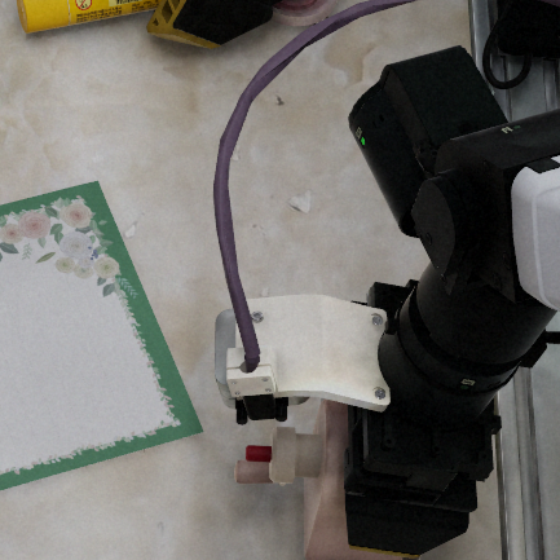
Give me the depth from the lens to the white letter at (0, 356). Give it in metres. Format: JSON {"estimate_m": 1.21}
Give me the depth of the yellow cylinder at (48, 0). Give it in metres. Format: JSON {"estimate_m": 1.31}
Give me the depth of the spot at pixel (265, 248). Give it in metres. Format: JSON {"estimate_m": 1.27}
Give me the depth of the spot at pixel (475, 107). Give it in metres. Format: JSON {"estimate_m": 0.99}
